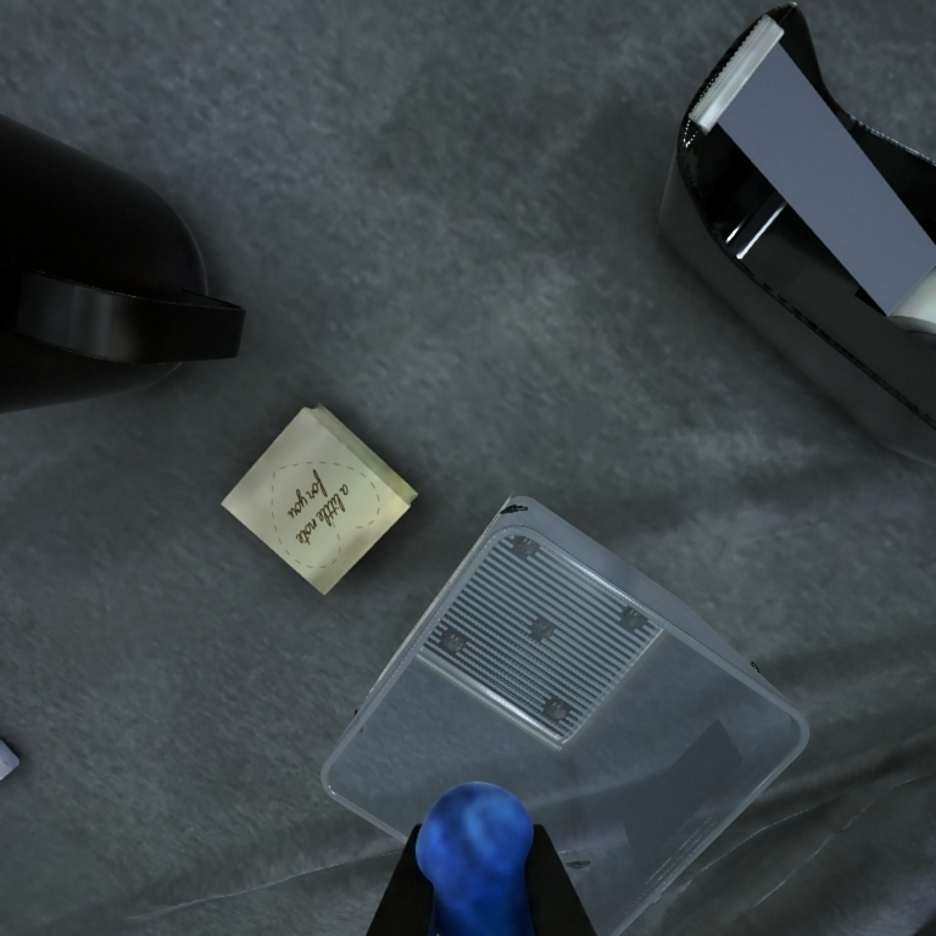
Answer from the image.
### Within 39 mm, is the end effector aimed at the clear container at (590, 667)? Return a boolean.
false

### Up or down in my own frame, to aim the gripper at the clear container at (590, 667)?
For pointing at the clear container at (590, 667), the required vertical shift in the tool frame is down.

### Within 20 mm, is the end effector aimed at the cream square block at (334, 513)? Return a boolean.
false

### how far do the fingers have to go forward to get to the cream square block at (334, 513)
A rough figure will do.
I'd say 12 cm.

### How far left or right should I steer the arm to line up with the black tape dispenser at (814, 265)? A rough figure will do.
For the black tape dispenser at (814, 265): 9 cm to the right.

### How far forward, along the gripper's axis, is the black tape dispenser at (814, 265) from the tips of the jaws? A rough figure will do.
Around 10 cm to go.

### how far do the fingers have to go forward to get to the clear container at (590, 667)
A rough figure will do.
Something like 11 cm.

